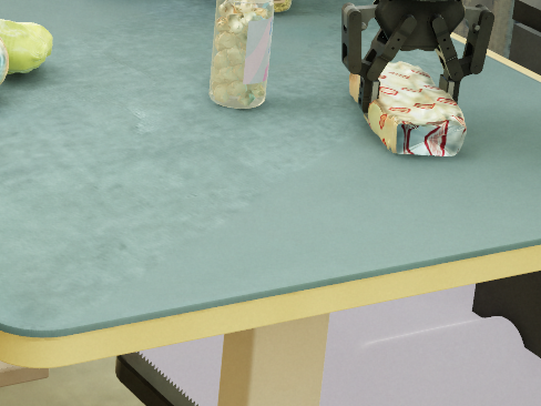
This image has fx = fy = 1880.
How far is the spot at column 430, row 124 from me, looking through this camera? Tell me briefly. About 1.65 m.
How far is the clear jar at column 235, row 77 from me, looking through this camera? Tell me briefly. About 1.72 m.
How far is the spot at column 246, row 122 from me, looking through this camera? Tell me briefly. About 1.70 m.
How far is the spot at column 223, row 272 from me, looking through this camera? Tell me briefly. About 1.40 m.
